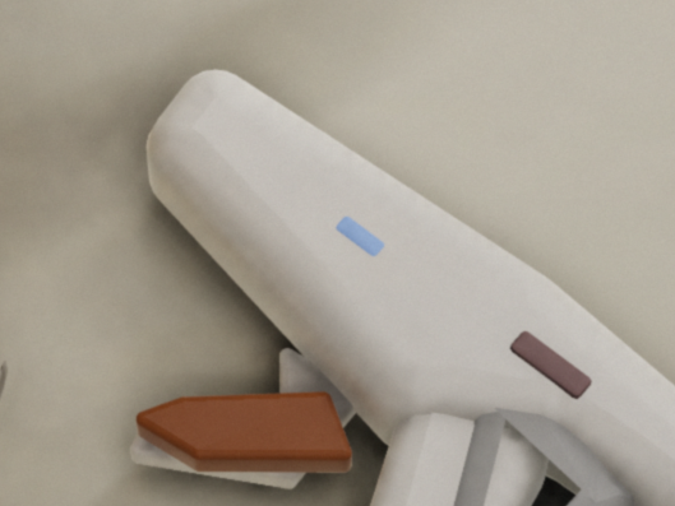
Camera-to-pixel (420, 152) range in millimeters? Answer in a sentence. Measured from the camera, pixel (420, 152) is 628 millimetres away.
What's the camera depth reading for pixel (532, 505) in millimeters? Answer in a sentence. Pixel (532, 505) has a depth from the camera of 597 millimetres.
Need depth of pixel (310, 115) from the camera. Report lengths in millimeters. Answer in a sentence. From the lens, pixel (310, 115) is about 631 millimetres away.
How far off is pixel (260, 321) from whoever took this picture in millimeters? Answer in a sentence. The camera is separated from pixel (260, 321) by 612 millimetres.
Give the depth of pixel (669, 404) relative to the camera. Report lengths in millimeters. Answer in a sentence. From the viewpoint of this photo, pixel (669, 404) is 572 millimetres away.
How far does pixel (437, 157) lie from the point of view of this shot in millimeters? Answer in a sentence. Along the camera's viewing axis, pixel (437, 157) is 628 millimetres out.
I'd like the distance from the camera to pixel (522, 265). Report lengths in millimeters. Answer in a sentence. From the lens, pixel (522, 265) is about 585 millimetres away.
